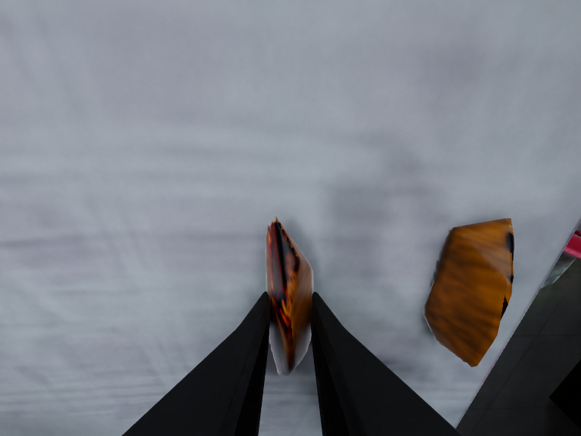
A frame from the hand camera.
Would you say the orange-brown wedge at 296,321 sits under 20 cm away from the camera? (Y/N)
Y
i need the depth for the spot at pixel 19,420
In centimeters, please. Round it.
17 cm
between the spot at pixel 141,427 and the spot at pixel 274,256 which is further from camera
the spot at pixel 274,256
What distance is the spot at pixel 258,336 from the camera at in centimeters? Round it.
7 cm
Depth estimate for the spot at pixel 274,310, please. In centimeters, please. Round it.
9 cm
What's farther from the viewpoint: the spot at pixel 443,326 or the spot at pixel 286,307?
the spot at pixel 443,326
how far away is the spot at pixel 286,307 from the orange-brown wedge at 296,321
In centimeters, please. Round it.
1 cm
